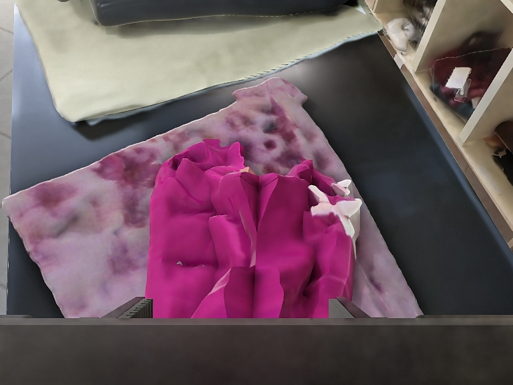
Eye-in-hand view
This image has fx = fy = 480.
(1) the 3d offset from hand to the spot at pixel (284, 220) in hand frame
Answer in a sentence.
Solution: The fingertips need to go 23 mm to the right, 35 mm up and 88 mm forward.
(2) the 3d offset from hand to the spot at pixel (132, 132) in hand frame
Answer in a sentence.
Solution: The fingertips need to go 90 mm to the left, 102 mm up and 181 mm forward.
(3) the 3d offset from hand to the spot at pixel (324, 49) in hand frame
Answer in a sentence.
Solution: The fingertips need to go 67 mm to the right, 184 mm up and 229 mm forward.
